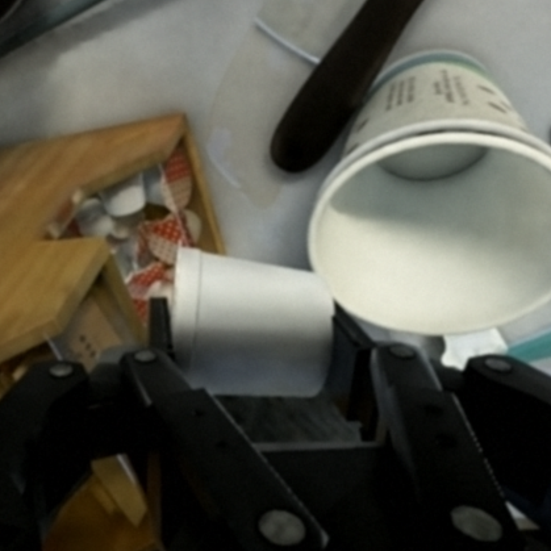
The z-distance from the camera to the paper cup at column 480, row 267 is 26 centimeters.
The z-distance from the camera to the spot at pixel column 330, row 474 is 9 centimeters.
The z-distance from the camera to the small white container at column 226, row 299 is 15 centimeters.
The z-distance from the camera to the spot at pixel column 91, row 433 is 11 centimeters.
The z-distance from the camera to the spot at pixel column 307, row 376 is 16 centimeters.
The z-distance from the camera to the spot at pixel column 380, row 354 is 13 centimeters.
